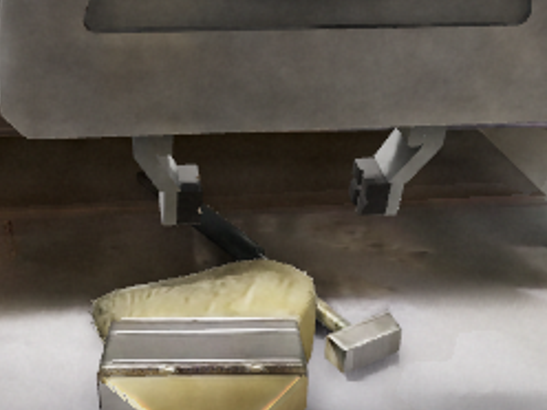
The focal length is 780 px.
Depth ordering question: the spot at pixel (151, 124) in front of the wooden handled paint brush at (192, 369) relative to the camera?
Yes

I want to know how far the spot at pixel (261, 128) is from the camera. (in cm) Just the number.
26.6

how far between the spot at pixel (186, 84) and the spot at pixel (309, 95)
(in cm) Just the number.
4.2

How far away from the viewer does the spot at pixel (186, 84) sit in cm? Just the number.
24.9

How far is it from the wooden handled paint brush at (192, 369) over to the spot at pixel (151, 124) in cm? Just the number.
9.8

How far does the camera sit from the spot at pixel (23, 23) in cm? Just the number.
22.5

